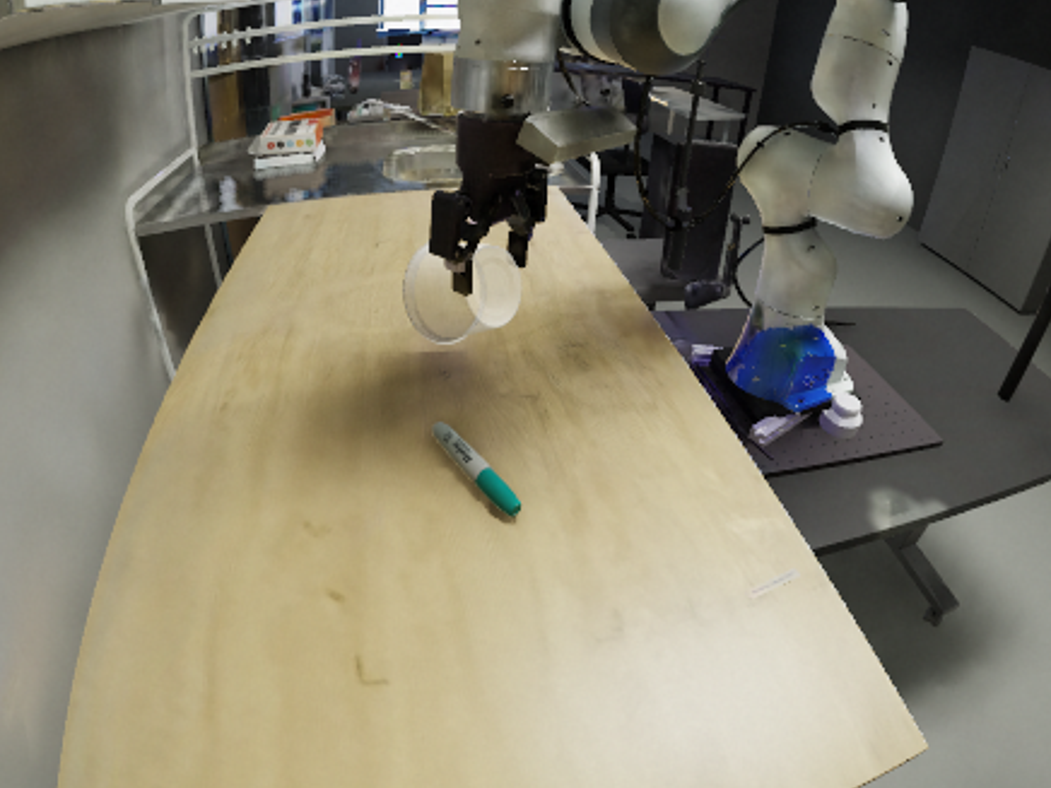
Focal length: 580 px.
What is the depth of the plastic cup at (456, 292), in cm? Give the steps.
Actual size ~ 12.3 cm
Opposite edges: (402, 292), (520, 292)
Size in the image = 520 - 402 = 118 px
Depth = focal length * actual size / size in the image = 580 * 12.3 / 118 = 60.5 cm
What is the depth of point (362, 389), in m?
0.615
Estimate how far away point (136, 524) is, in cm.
42.3
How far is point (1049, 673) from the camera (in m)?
1.289
